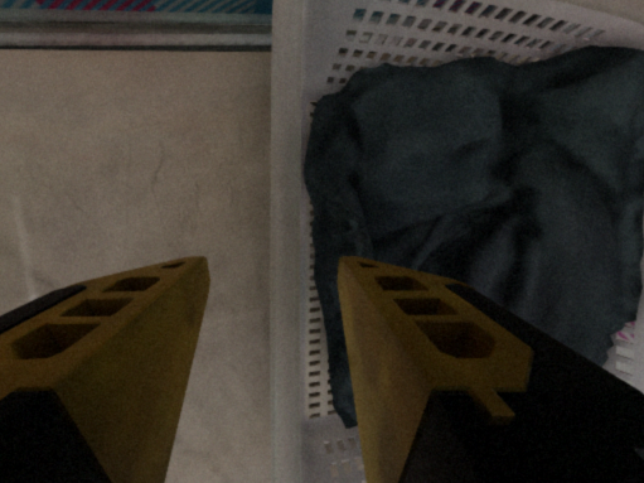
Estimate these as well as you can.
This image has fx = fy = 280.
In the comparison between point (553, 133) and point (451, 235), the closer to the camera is point (553, 133).
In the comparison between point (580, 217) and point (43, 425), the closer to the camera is point (43, 425).
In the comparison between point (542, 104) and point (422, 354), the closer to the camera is point (422, 354).
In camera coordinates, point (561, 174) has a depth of 8.1 inches.
